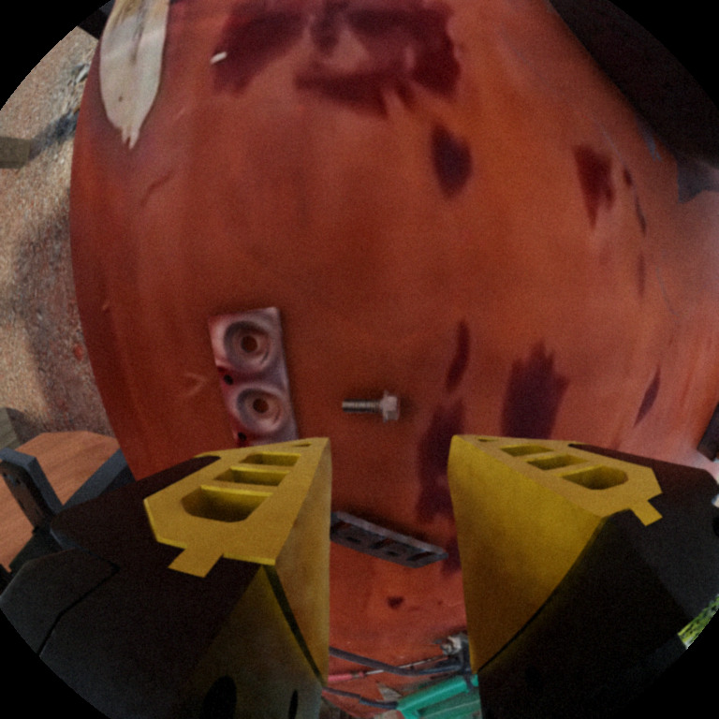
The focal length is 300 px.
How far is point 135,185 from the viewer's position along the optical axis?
0.089 metres

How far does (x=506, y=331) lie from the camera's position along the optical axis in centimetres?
11.1

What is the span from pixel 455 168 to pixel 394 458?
4.80 inches

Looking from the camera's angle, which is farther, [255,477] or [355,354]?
[355,354]

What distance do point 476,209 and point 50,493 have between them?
1.136 ft

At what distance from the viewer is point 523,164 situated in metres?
0.090

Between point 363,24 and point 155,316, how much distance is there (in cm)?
15.5

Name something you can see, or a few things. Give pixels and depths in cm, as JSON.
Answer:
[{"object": "slotted metal plate", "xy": [402, 550], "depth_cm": 13.7}, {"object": "grinder cord", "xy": [368, 663], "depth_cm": 15.9}]

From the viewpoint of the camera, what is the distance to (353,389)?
118mm

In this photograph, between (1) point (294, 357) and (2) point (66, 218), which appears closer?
(1) point (294, 357)

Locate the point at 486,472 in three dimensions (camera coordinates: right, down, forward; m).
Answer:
(0.026, 0.023, 0.055)

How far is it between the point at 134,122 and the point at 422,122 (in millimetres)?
127

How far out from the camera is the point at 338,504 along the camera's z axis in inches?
5.42

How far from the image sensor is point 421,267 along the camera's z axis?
0.340 ft

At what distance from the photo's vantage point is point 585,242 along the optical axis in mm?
99

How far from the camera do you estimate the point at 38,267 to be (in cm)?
76.0

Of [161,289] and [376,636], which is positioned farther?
[376,636]

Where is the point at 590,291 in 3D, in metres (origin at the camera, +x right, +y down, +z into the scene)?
(0.104, -0.031, 0.106)
